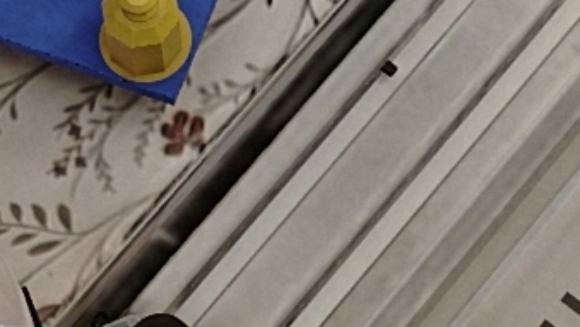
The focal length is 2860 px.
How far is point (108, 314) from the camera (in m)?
0.905
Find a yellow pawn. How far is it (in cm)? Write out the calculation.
Location: (136, 17)
Endpoints: (106, 31), (179, 19)
Span in pixels = √((179 − 106)² + (31 − 19)²) = 74 px
True span ≈ 2.2 cm
Depth = focal length × true span ÷ span in pixels = 2860 × 2.2 ÷ 74 = 85.0 cm
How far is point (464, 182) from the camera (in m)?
0.893
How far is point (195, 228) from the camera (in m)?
0.916
